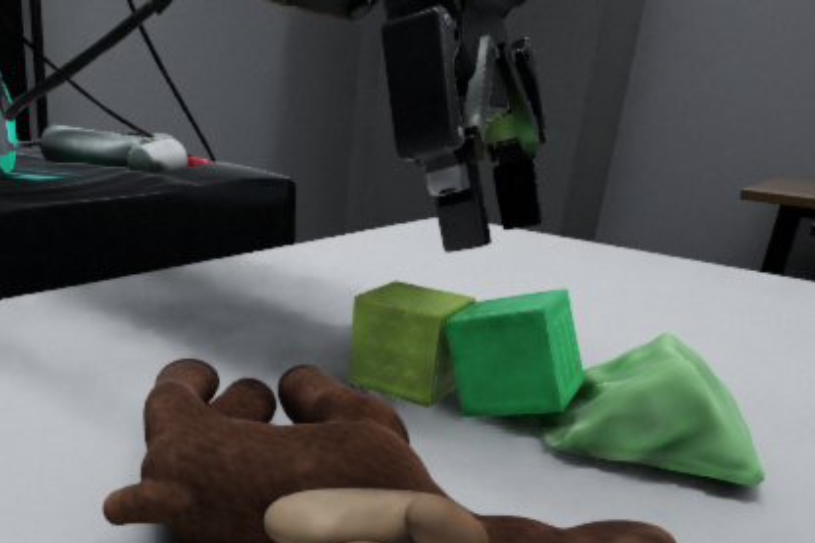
Along the camera's viewing axis, the yellow green cube near (398, 359) is three hundred ninety-eight millimetres out.
From the lens, the green cube near (520, 330) is about three hundred fifty-eight millimetres away.
For the green cube near (520, 330), the width is sixty-nine millimetres.
